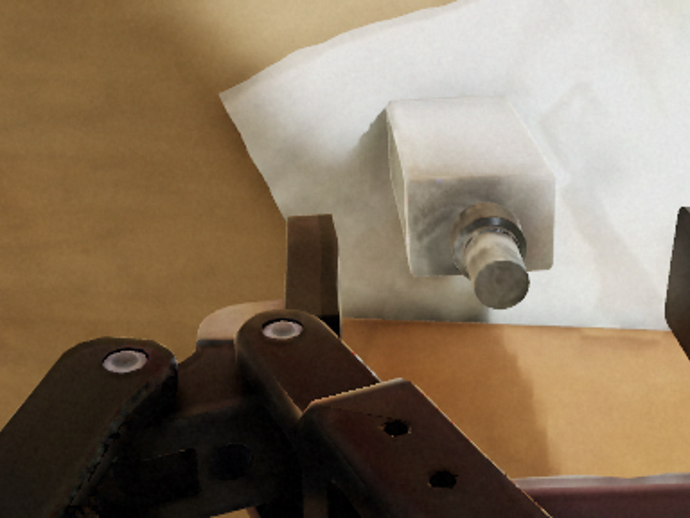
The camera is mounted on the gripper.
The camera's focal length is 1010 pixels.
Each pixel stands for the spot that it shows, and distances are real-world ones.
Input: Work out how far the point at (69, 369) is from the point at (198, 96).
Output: 14.4 centimetres
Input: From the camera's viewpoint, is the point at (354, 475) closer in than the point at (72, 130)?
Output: Yes
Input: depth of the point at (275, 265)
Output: 27.0 centimetres
